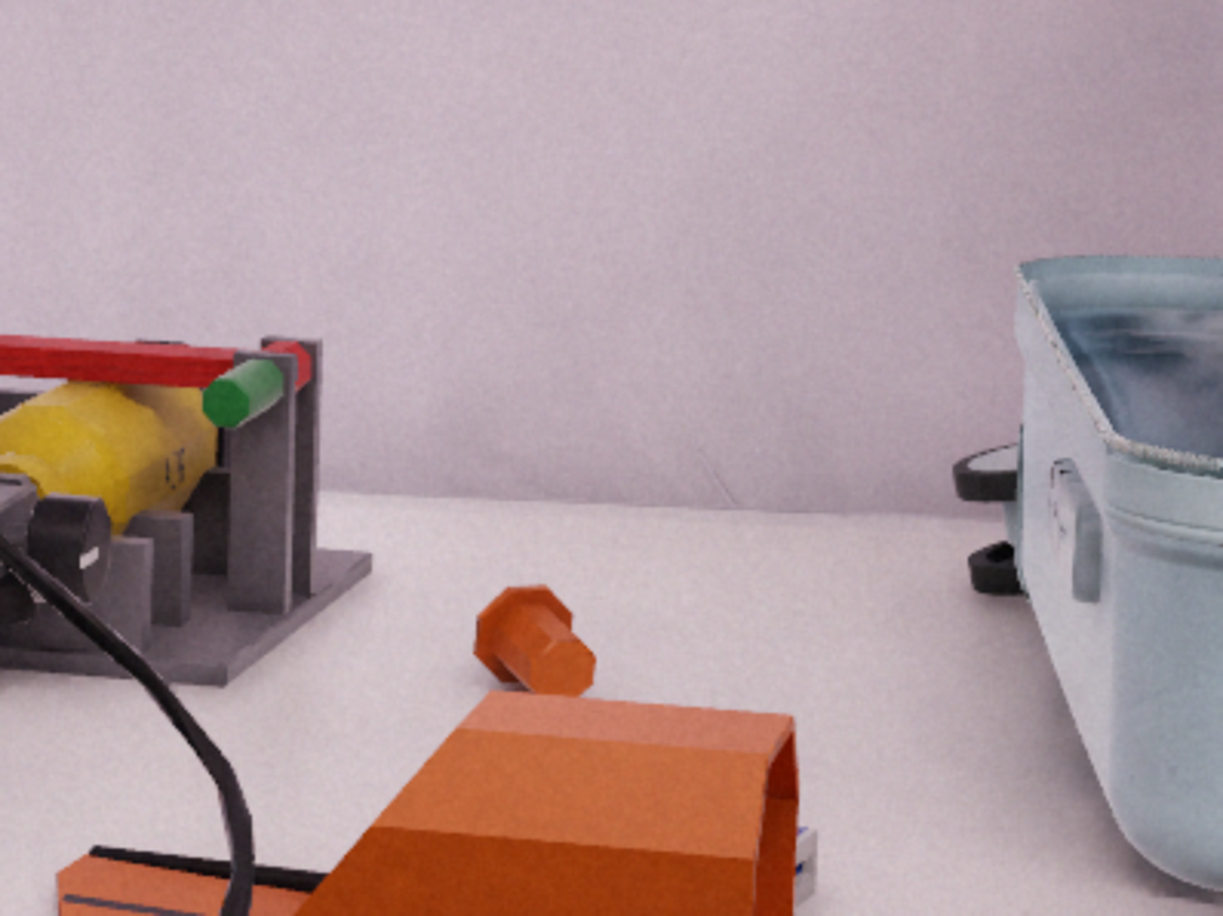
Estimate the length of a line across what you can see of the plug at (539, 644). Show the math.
Real span ≈ 3.1 cm
Edge pixels: (502, 682), (571, 613)
Span in the image = √((571 - 502)² + (682 - 613)²) = 98 px
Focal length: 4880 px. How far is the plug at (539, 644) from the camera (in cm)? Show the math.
Depth = focal length × real span / span in the image = 4880 × 3.1 / 98 = 154.4 cm
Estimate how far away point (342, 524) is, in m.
1.829
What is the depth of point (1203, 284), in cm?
167.8
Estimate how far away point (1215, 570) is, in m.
1.291
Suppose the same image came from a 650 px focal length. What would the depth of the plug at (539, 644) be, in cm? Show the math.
Depth = focal length × real span / span in the image = 650 × 3.1 / 98 = 20.6 cm
